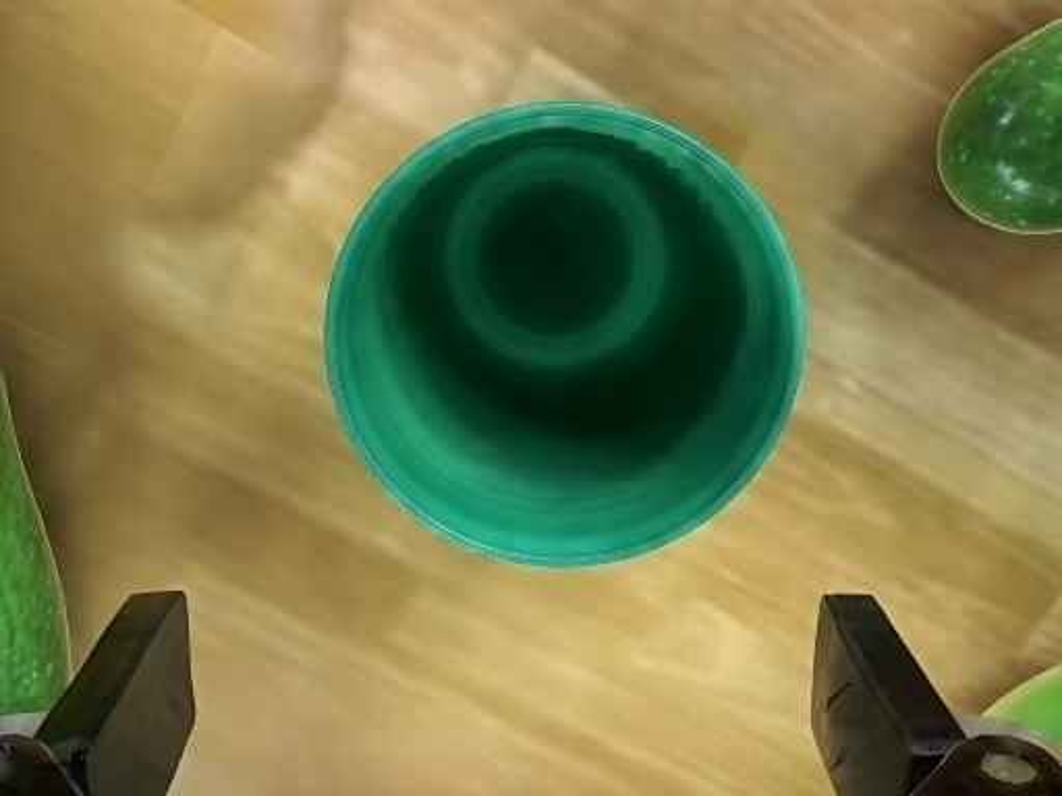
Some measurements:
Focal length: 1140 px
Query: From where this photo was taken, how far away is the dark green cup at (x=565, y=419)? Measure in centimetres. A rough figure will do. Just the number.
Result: 24
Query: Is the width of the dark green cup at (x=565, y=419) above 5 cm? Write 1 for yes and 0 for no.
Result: 1
